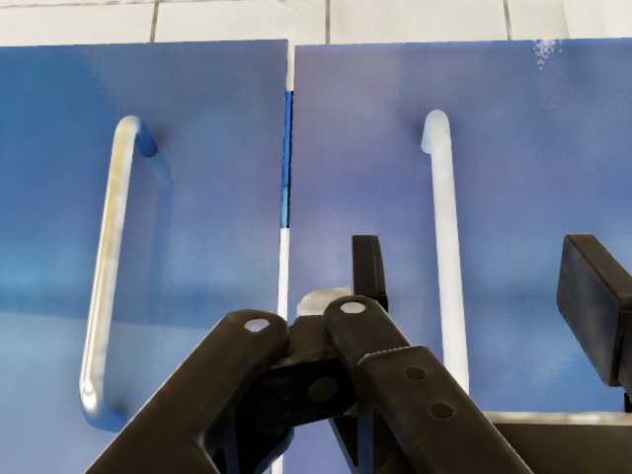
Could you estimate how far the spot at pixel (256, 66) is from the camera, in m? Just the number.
0.261
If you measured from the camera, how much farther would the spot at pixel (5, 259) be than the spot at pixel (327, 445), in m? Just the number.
0.031
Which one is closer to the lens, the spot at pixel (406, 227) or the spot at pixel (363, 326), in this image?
spot at pixel (363, 326)
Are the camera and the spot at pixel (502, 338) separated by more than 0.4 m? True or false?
False.
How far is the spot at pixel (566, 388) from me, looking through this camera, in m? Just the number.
0.206
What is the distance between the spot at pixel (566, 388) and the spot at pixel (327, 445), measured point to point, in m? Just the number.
0.079
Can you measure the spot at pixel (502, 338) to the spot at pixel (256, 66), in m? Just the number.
0.143
